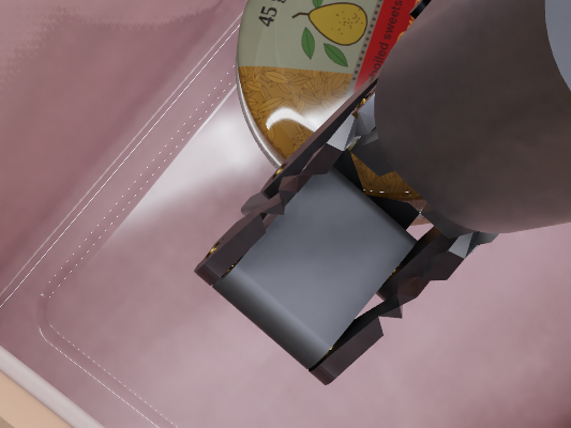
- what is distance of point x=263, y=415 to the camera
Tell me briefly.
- Maybe 51.2 cm.
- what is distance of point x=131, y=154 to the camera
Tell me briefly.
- Maybe 53.0 cm.
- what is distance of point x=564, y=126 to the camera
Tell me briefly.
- Maybe 28.5 cm.
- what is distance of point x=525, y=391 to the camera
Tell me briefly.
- Maybe 51.1 cm.
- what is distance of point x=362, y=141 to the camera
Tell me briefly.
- Maybe 37.9 cm.
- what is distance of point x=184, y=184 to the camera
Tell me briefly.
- Maybe 53.0 cm.
